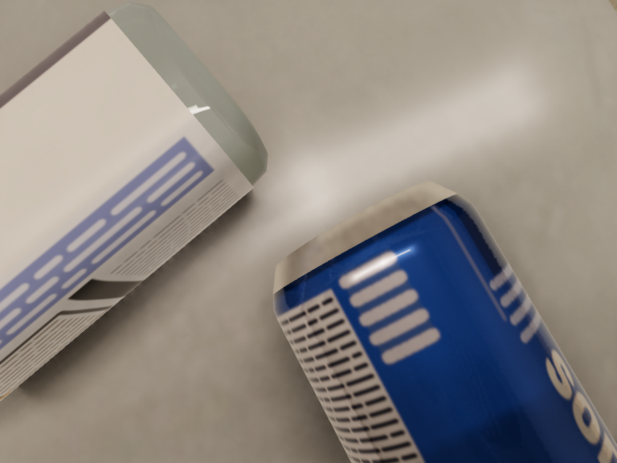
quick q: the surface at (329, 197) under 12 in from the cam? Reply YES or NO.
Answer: YES.
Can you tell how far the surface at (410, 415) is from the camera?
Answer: 103 mm.
